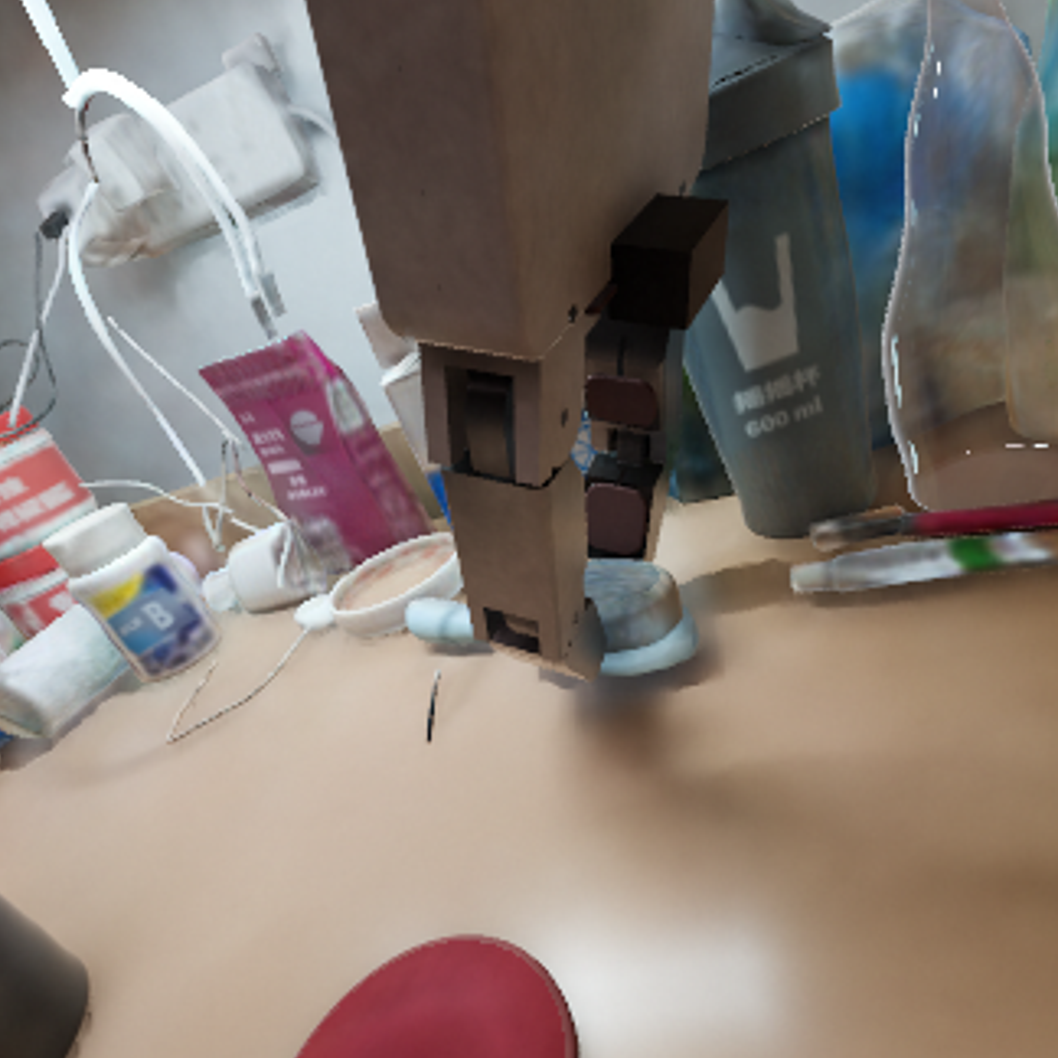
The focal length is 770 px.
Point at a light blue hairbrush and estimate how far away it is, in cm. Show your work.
Location: (644, 589)
Endpoints: (633, 562), (651, 669)
Size in pixels = sqrt((651 - 633)^2 + (669 - 562)^2) = 109 px
True size ≈ 4.9 cm
Depth = focal length * true size / size in pixels = 770 * 4.9 / 109 = 34.6 cm
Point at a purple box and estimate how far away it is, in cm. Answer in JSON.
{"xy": [354, 517], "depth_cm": 54.6}
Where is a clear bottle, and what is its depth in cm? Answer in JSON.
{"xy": [958, 426], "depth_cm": 32.3}
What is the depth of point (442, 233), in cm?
16.7
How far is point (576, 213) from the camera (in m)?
0.188
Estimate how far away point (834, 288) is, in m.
0.329
